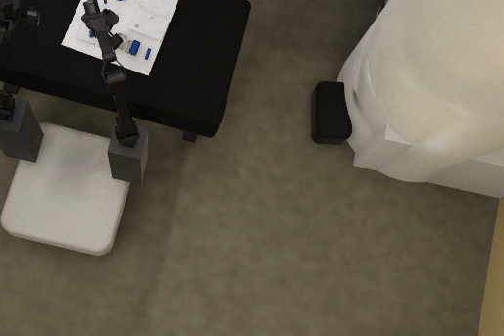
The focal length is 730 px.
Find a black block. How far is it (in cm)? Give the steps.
Pixel: (326, 132)
Endpoints: (331, 81), (331, 144)
Size in pixels = 144 - 81 = 63 px
Physical size ≈ 33.8 cm
Depth = focal length × physical size / size in pixels = 730 × 33.8 / 63 = 391.7 cm
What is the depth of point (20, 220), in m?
3.349
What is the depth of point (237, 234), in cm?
374.1
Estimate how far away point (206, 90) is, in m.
3.130
